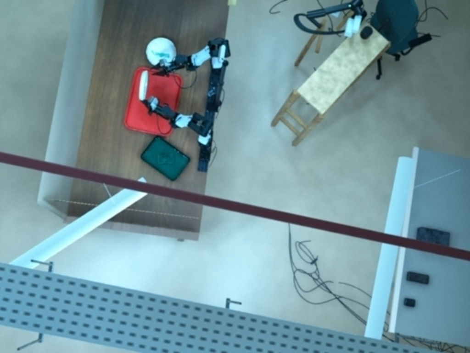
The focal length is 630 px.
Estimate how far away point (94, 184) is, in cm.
382.4
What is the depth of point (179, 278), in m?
4.540
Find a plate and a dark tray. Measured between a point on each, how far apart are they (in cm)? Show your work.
Plate: pixel (142, 92), depth ≈ 366.9 cm
Dark tray: pixel (150, 155), depth ≈ 388.3 cm
Offset in the image plane ≈ 36.0 cm
Depth offset = 388.3 − 366.9 = 21.4 cm
Straight-line distance = √(offset in the image plane² + depth offset²) = √(36.0² + 21.4²) = 41.9 cm
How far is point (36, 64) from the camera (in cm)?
468.4
